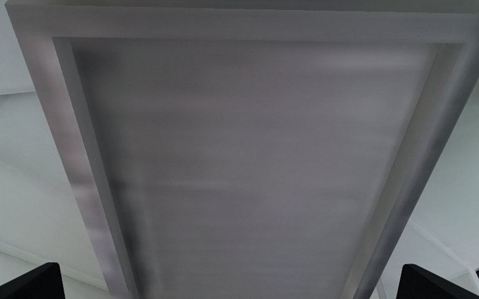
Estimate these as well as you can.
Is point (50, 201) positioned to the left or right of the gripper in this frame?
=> left
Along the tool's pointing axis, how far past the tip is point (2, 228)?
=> 9.5 inches
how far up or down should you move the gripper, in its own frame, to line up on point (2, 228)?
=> 5.5 inches down
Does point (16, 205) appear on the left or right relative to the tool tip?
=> left
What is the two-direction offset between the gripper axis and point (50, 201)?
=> 7.3 inches left / 5.6 inches down
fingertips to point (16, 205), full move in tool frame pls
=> 8.1 inches left / 5.2 inches down / 10.6 inches forward
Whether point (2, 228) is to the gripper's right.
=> nope
